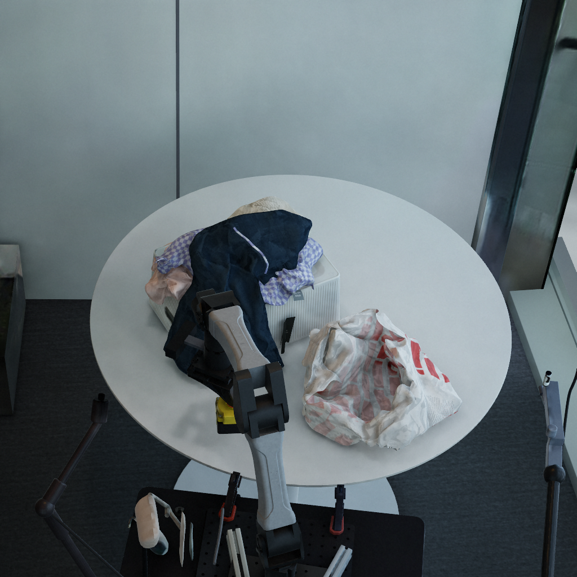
Prompt: Check whether the white bag measures more than 0.7 m from side to side. Yes or no?
Response: no

Prompt: Which one is farther, camera-wise: the headset at [152, 536] or the purple checkered cloth at [273, 289]?
Response: the purple checkered cloth

Prompt: Estimate the camera's range to the white bag.
Response: 2.94 m

